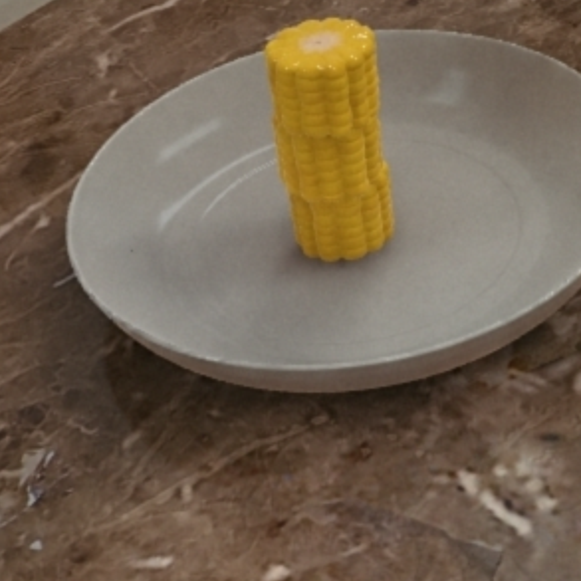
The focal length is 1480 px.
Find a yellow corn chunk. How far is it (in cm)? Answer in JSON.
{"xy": [357, 153], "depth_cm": 61.7}
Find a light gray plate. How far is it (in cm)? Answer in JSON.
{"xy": [508, 135], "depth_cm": 69.5}
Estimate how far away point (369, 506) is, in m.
0.547
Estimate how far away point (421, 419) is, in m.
0.577
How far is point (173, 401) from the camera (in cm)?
61.2
